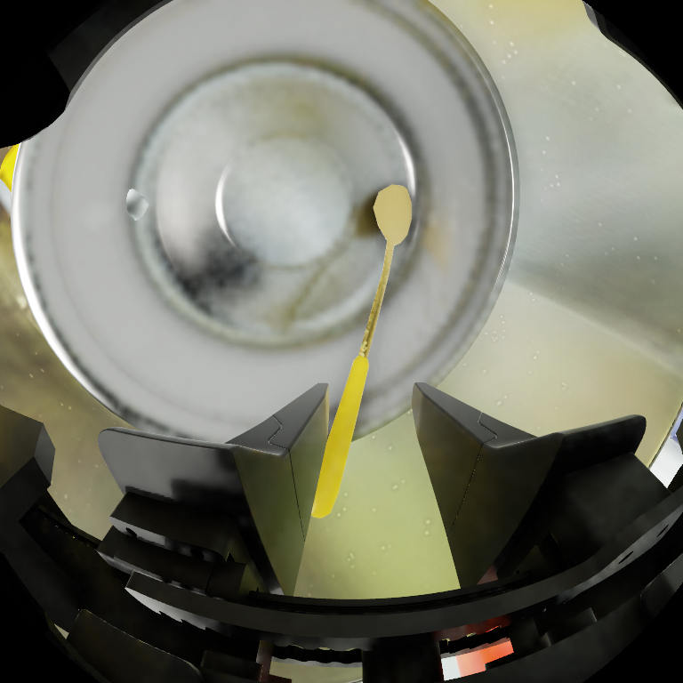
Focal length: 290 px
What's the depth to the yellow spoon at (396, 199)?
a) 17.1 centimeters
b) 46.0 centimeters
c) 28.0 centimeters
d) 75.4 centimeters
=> a)
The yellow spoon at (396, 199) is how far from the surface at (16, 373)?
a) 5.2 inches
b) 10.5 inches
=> b)
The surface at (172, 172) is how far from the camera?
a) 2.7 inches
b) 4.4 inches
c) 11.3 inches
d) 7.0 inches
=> b)
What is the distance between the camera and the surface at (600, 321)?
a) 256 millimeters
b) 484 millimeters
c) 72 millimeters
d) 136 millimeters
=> d)
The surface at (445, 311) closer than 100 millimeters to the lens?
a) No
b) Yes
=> a)
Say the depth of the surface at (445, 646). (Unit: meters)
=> 0.028 meters.
